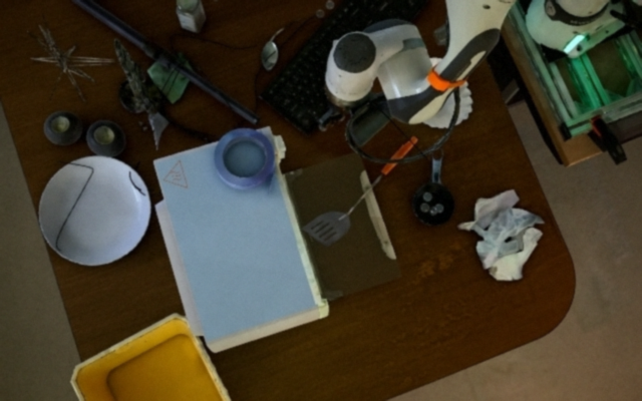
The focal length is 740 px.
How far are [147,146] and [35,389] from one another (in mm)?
1039

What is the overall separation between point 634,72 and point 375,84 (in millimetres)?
582

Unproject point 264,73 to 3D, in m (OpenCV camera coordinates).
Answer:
(-0.122, -0.273, 1.584)

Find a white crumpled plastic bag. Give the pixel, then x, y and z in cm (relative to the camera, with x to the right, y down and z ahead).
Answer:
(500, 227), at (36.6, 5.4, 150.4)

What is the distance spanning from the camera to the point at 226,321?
1.281m

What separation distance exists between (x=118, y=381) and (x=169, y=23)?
2.487ft

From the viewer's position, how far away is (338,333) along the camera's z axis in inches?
58.51

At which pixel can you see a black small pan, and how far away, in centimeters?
(434, 187), 152.8 centimeters

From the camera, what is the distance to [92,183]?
1.516m

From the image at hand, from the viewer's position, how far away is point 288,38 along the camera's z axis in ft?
5.253

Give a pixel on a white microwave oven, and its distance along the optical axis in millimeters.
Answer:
[240, 277], 1298 millimeters

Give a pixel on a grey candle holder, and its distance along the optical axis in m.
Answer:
[99,137], 1.487 m

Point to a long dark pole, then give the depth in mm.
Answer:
(86, 4), 1565 mm

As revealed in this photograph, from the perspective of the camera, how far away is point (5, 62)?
156.4 centimetres

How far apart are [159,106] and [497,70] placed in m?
0.840

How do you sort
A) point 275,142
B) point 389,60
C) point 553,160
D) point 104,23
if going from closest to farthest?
1. point 389,60
2. point 275,142
3. point 104,23
4. point 553,160

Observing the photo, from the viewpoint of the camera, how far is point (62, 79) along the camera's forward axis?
1.562 meters

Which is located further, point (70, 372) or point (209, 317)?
point (70, 372)

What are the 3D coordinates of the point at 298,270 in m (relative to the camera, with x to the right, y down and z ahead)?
(-0.040, 0.124, 1.305)

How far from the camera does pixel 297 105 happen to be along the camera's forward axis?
61.12 inches

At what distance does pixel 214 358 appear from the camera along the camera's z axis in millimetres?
1467

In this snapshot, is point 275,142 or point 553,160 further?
point 553,160

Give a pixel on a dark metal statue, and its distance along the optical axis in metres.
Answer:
(135, 101), 1.535 metres
